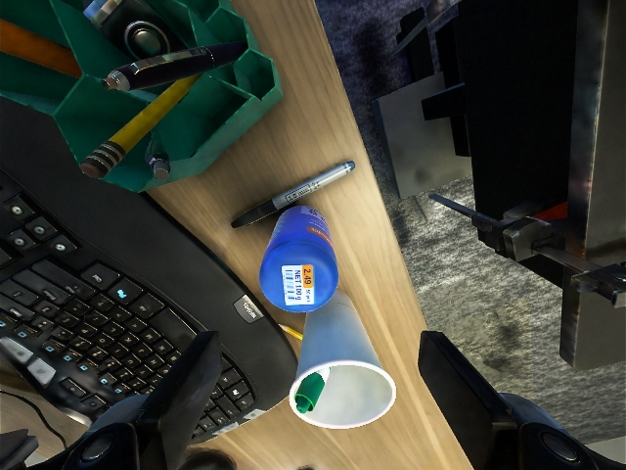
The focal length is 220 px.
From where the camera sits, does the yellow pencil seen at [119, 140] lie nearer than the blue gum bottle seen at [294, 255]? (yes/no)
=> Yes
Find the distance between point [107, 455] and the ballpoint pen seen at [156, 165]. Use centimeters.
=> About 10.3 cm
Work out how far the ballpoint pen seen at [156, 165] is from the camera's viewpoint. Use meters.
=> About 0.104 m
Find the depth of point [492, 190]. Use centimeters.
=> About 39.1 cm
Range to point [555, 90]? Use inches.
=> About 9.6 in
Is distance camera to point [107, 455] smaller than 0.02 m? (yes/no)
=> No
